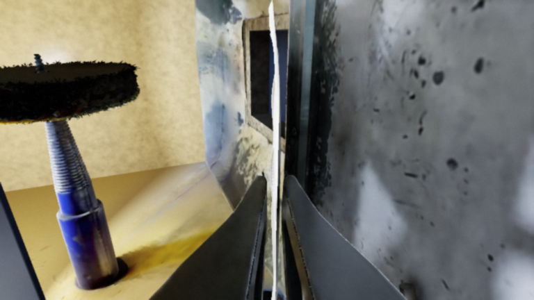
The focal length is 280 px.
I need the distance between the fingertips and the buffing wheel at 28,98. 14 cm
What's the distance from my viewpoint to the blue tapered cylinder at 82,228? 23 cm
How much left-right adjustment before the fingers are lined up with the blue tapered cylinder at 82,228? left by 15 cm
